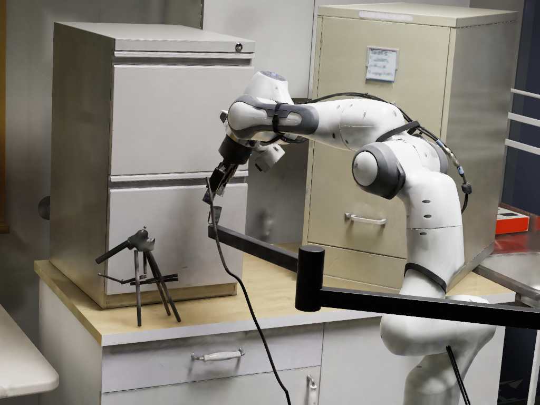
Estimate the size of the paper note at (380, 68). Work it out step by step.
Actual span ≈ 7.7 cm
Endpoints: (379, 80), (384, 51)
Span in pixels = sqrt((384 - 379)^2 + (80 - 51)^2) = 29 px
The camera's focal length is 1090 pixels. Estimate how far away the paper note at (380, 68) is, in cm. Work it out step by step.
Distance from the camera = focal length * actual span / span in pixels = 1090 * 7.7 / 29 = 289.4 cm
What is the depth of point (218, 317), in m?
2.744
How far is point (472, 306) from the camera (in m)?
1.526
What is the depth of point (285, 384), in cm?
286.3
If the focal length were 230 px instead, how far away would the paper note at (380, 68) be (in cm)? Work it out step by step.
Distance from the camera = focal length * actual span / span in pixels = 230 * 7.7 / 29 = 61.1 cm
